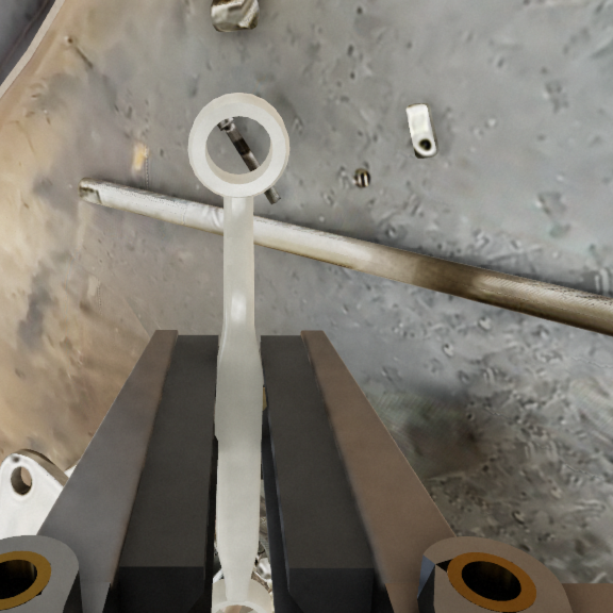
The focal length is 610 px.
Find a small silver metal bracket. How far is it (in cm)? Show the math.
Location: (416, 111)
Endpoints: (417, 103), (428, 157)
Span in the image = √((428 - 417)² + (157 - 103)²) = 55 px
Actual span ≈ 2.1 cm
Distance = focal length · actual span / span in the image = 610 · 2.1 / 55 = 23.3 cm
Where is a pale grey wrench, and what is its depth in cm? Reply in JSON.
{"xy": [237, 300], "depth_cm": 9.5}
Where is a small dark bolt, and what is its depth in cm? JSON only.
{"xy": [222, 123], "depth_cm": 28.1}
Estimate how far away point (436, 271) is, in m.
0.245
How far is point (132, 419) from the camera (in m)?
0.079
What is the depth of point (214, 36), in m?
0.276
